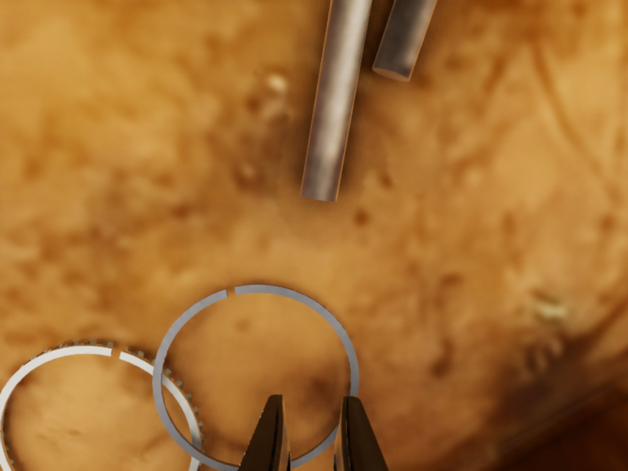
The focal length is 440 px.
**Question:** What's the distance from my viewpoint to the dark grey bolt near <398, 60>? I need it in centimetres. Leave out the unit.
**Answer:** 9.0

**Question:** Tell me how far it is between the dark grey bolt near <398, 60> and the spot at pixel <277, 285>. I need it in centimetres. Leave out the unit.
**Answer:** 5.8

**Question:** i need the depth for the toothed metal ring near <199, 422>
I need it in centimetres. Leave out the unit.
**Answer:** 11.9

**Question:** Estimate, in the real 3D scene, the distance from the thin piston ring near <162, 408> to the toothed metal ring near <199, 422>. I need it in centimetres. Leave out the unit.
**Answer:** 1.2

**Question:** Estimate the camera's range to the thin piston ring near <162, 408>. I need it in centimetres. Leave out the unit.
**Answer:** 11.2

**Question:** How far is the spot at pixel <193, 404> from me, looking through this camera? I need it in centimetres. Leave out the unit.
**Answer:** 11.8

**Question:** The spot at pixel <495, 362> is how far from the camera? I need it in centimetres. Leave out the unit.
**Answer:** 11.5

